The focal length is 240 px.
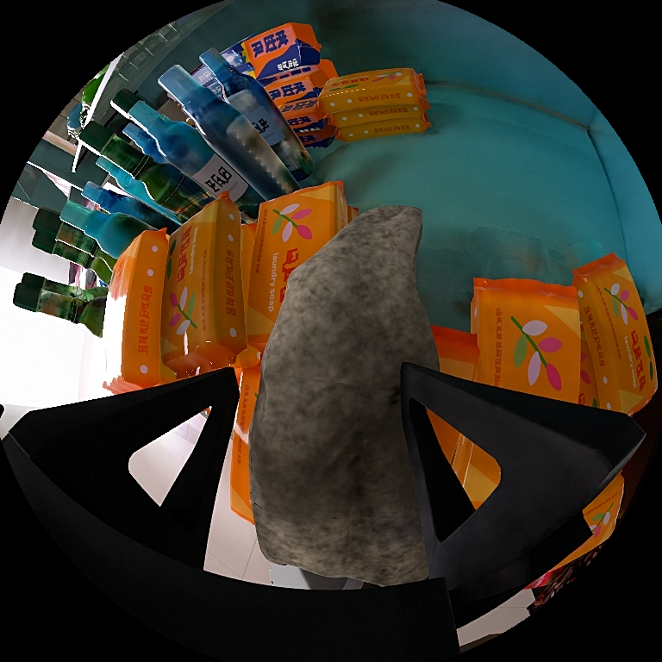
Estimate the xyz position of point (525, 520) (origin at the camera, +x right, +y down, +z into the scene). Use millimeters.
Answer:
(30, 29, 19)

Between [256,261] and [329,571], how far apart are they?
17.7 cm

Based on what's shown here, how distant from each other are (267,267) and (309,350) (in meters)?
0.083

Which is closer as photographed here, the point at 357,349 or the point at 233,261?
the point at 357,349

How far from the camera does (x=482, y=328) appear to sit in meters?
0.097

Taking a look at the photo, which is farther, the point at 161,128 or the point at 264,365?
the point at 161,128

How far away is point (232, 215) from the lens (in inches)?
5.88

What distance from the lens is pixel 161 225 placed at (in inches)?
8.65

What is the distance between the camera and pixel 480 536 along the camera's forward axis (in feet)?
0.091

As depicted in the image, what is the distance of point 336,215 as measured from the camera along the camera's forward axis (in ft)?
0.449

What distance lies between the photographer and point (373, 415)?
0.084 m

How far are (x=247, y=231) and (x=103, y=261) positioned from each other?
206 millimetres

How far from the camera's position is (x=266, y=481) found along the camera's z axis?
7.3 centimetres

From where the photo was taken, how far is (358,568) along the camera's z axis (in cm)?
6.7

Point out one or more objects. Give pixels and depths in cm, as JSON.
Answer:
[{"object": "grey cloth", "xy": [315, 469], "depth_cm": 7.6}, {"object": "orange soap package", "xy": [193, 260], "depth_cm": 13.3}]

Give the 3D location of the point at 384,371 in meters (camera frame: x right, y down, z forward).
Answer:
(0.020, 0.015, 0.088)

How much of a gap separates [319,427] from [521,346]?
0.096 m

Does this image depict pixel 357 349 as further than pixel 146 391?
Yes
